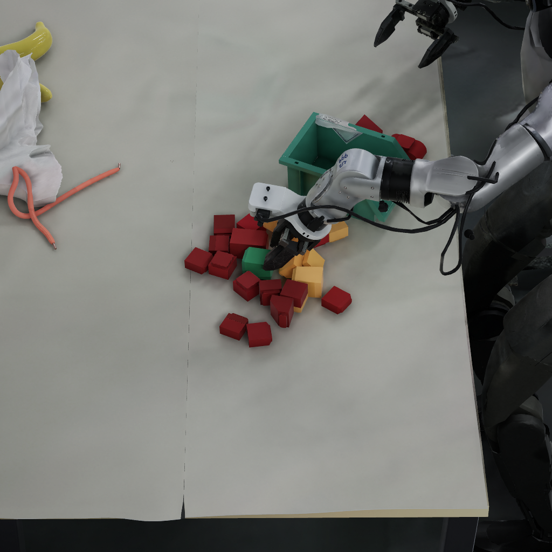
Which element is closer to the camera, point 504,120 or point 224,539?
point 224,539

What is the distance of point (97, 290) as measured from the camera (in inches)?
108.24

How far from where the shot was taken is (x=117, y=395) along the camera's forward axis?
2.612 metres

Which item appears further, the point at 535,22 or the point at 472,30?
the point at 472,30

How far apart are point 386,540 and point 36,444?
100.2 centimetres

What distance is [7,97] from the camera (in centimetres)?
282.7

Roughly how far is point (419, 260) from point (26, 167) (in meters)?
0.611

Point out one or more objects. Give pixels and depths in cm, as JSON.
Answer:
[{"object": "orange cord", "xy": [50, 238], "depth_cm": 281.5}, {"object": "yellow block", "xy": [314, 274], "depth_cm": 271.9}, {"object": "red block", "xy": [244, 290], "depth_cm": 271.7}]

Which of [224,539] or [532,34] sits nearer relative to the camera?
[532,34]

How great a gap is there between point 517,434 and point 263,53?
2.455 ft

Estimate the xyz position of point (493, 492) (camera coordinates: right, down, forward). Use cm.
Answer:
(39.6, 39.5, 344.3)

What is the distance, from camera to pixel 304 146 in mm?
2867

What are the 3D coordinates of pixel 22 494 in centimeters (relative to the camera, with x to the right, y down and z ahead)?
(-33.6, 28.9, 249.9)

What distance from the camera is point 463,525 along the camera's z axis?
2.558 metres

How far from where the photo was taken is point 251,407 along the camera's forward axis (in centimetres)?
259.3

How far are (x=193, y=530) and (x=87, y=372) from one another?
83.2 centimetres

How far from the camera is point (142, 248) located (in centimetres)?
280.6

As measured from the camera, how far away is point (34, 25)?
317.0 cm
